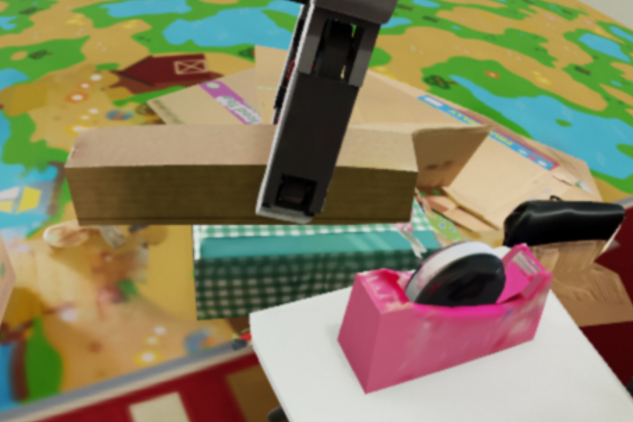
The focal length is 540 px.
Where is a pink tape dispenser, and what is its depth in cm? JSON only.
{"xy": [380, 315], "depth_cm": 37.3}
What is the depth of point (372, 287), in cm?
39.1
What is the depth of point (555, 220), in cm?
81.5
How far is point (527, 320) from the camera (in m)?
0.47
